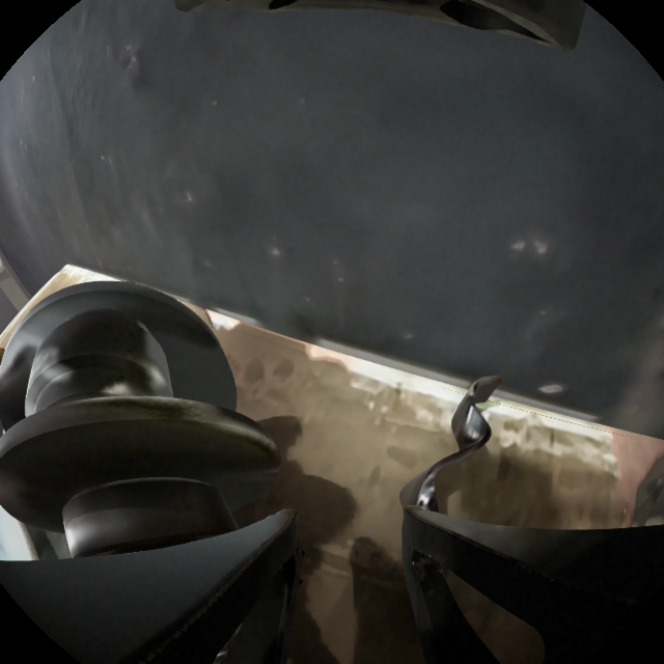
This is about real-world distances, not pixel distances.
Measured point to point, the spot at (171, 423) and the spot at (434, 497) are 8 centimeters apart.
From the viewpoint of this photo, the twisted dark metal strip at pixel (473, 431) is 11 centimeters away.
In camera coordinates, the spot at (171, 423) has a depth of 5 centimeters.
